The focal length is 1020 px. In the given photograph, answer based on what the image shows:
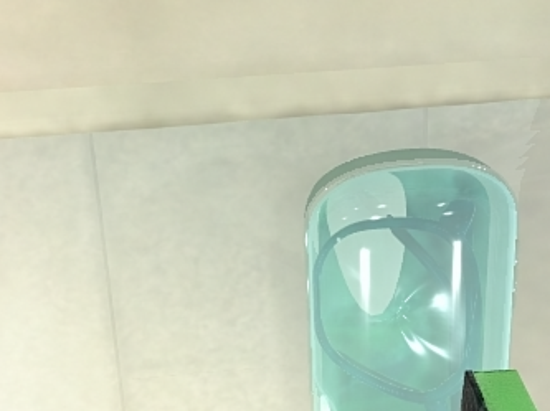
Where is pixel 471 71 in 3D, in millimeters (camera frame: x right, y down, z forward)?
(37, -25, 188)

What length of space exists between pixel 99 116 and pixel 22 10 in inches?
1.03

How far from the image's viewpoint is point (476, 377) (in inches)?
5.88

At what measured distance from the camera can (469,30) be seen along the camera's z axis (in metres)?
0.191

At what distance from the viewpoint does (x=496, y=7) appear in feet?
0.633

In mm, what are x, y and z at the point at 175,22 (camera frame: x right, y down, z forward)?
(-19, -34, 189)

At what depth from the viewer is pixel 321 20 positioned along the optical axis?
191 mm

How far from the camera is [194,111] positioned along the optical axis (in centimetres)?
18.5

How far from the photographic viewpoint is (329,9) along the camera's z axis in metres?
0.191

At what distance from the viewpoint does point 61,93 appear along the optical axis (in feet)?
0.602

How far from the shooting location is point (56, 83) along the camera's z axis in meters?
0.185

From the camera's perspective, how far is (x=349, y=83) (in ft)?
0.613

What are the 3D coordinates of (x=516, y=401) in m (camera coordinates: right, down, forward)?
(0.034, 0.028, 0.144)
